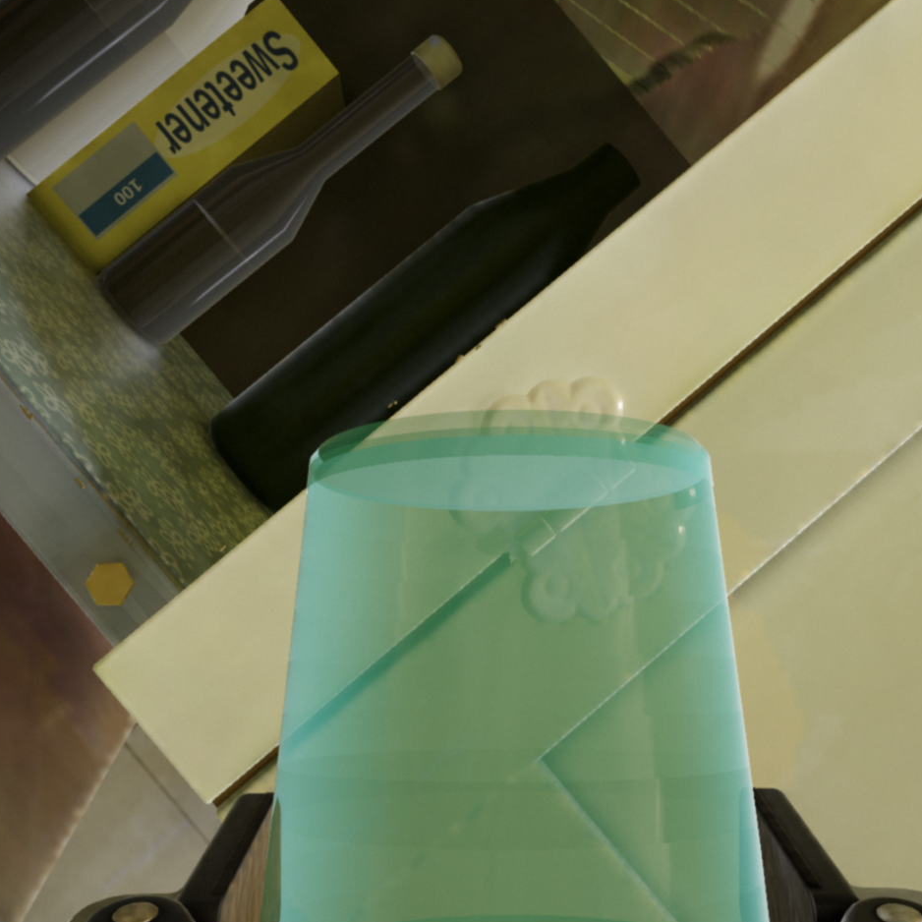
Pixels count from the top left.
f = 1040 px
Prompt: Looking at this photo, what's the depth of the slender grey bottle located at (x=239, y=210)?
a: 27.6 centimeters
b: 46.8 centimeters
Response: b

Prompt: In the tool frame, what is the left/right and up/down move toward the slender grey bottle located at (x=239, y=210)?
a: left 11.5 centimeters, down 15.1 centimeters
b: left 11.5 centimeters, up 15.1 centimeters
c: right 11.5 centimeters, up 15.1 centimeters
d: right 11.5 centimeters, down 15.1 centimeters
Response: b

